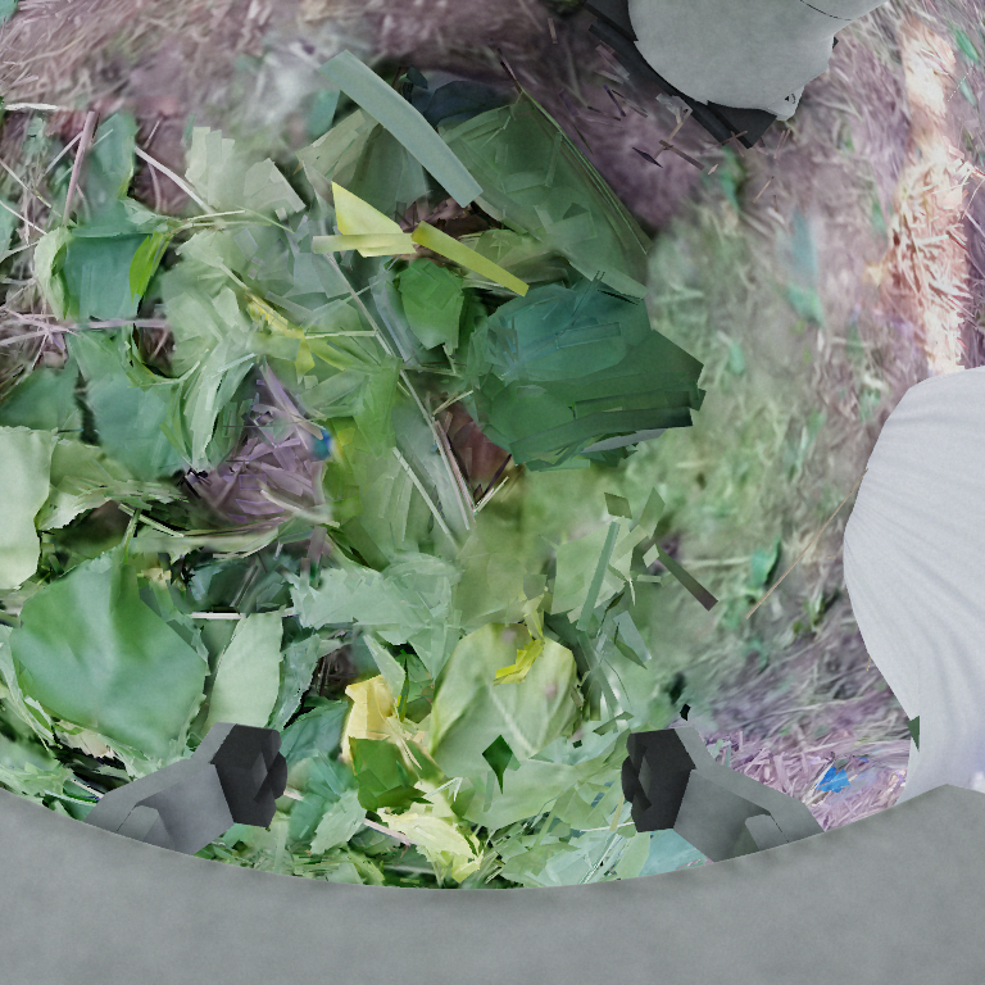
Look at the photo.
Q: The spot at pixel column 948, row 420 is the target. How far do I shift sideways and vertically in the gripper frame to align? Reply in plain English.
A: To center the spot at pixel column 948, row 420 on the tool axis, the gripper moves 0.391 meters to the right and 0.080 meters up.
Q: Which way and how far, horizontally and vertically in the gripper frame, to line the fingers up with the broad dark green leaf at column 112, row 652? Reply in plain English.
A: The in-plane displacement from the gripper axis to the broad dark green leaf at column 112, row 652 amounts to 0.237 meters to the left and 0.081 meters down.
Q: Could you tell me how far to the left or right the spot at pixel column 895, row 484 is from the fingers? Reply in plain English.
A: In the left-right direction, the spot at pixel column 895, row 484 is displaced from the claw by 0.363 meters to the right.
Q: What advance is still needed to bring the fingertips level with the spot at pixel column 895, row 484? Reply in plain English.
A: In the gripper's forward direction, the gap from the tips to the spot at pixel column 895, row 484 measures 0.238 meters.
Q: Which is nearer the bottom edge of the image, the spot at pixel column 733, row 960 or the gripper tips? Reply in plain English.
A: The spot at pixel column 733, row 960 is nearer the bottom of the image than the gripper tips.
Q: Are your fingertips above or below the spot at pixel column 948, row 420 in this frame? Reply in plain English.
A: In the frame, the fingertips are below the spot at pixel column 948, row 420.
